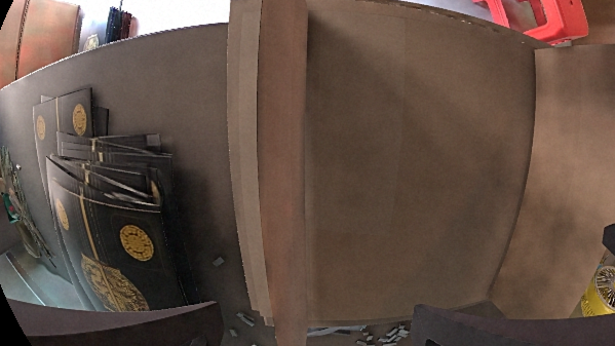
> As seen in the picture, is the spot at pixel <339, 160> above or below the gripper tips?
above
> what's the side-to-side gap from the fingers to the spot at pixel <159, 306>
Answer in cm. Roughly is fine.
left by 24
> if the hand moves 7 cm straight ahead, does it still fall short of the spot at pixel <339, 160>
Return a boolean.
true
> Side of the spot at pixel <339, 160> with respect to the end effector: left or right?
right
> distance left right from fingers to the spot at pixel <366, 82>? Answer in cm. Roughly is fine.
right by 4
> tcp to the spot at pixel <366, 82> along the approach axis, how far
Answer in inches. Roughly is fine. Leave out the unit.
6
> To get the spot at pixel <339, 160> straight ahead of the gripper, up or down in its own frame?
up
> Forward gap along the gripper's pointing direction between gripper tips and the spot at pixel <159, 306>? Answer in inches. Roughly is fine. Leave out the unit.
7
